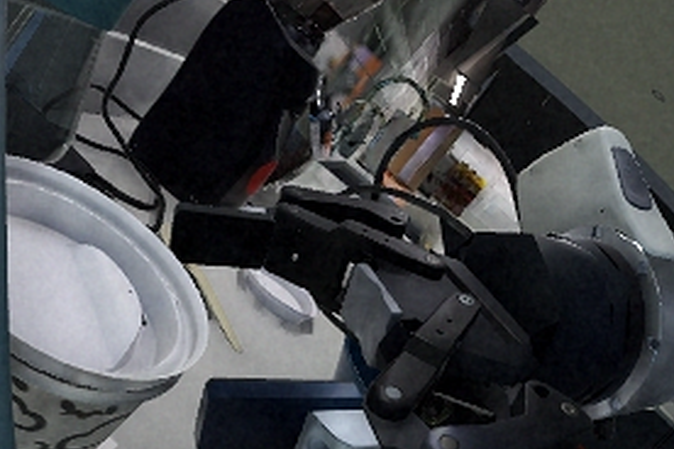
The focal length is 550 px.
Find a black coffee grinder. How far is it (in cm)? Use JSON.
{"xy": [235, 79], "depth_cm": 56.3}
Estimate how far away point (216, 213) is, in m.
0.197
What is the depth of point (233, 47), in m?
0.559
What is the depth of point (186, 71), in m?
0.573
